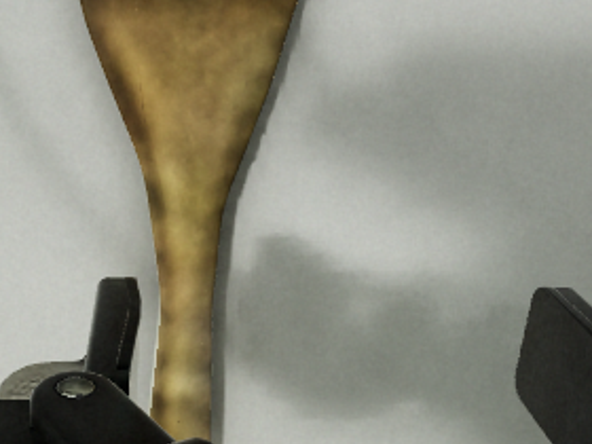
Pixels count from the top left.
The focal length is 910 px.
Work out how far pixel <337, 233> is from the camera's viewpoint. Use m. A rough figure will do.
Maybe 0.26m.
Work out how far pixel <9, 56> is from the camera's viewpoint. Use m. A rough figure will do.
Maybe 0.22m.
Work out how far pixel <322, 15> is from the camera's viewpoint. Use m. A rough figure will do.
Maybe 0.23m.
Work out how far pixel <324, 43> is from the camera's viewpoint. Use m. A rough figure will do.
Maybe 0.24m.
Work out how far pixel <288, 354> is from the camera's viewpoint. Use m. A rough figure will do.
Maybe 0.27m.
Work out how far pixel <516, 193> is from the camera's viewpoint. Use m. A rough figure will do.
Maybe 0.26m.
